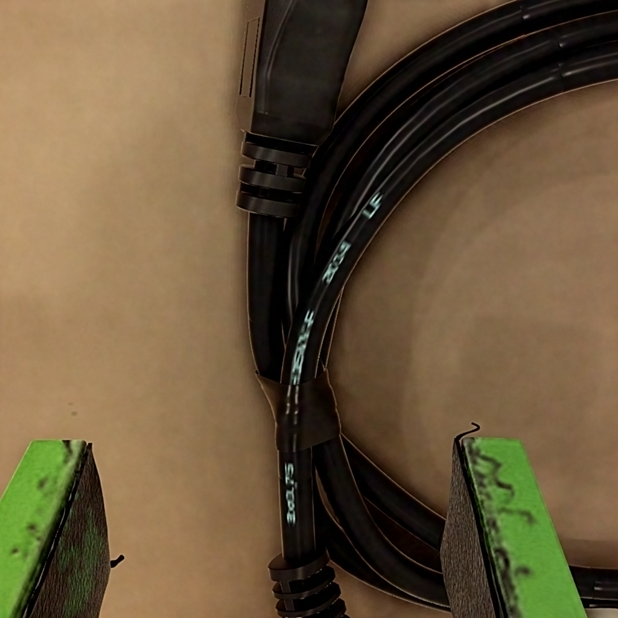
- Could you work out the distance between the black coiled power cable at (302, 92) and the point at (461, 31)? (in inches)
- roughly 1.3 inches
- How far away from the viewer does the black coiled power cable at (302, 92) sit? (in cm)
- roughly 12.4 centimeters
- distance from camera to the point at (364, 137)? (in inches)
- roughly 5.4 inches
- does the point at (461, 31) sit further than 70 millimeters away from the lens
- yep
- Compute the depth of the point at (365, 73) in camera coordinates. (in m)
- roughly 0.144 meters
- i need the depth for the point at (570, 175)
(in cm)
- roughly 14.9 centimeters
